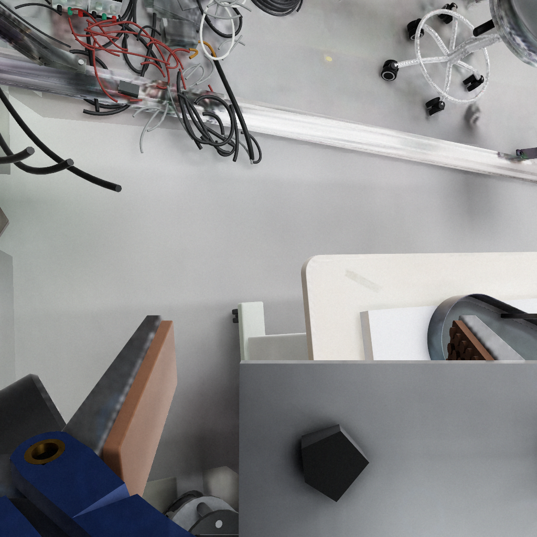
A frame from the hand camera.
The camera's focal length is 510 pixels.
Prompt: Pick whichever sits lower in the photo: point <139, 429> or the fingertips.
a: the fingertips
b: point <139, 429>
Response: b

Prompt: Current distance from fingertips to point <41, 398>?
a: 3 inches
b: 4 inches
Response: b

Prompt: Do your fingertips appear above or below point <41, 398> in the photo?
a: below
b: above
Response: b

